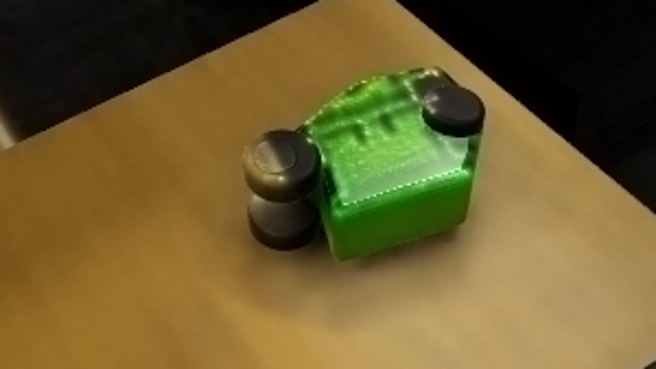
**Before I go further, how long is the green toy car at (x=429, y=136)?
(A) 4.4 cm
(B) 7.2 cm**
(B) 7.2 cm

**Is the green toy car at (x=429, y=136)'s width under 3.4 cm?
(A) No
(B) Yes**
(A) No

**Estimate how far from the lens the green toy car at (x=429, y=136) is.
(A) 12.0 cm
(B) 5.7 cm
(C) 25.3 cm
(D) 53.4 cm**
(C) 25.3 cm

